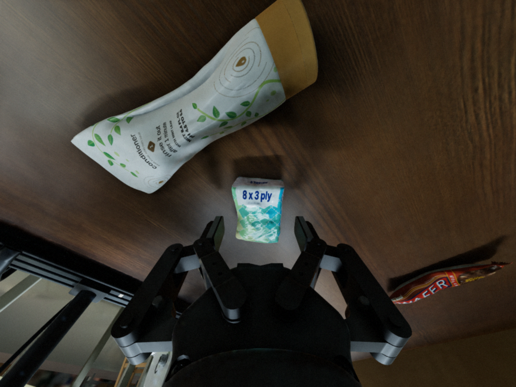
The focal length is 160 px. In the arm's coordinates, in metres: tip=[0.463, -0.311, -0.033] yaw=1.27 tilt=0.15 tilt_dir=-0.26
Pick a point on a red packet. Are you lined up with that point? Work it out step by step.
Red packet: pixel (413, 294)
Going straight down, the gripper lands at: (259, 208)
Gap right in the picture ≈ 0.262 m
Gap up in the picture ≈ -0.169 m
Picture right, in the arm's axes = (cos(yaw), sin(yaw)) = (cos(1.27), sin(1.27)) = (0.296, 0.955)
Picture up, in the arm's axes = (-sin(yaw), cos(yaw)) = (-0.955, 0.296)
Move = gap right * picture right + gap up * picture up = 0.262 * (0.296, 0.955) + (-0.169) * (-0.955, 0.296) = (0.239, 0.200) m
New position = tip + move = (0.463, -0.311) + (0.239, 0.200) = (0.702, -0.111) m
Length of the move = sqrt(0.239^2 + 0.200^2) = 0.312 m
Lined up (within 0.02 m)? 0.312 >= 0.02, so no
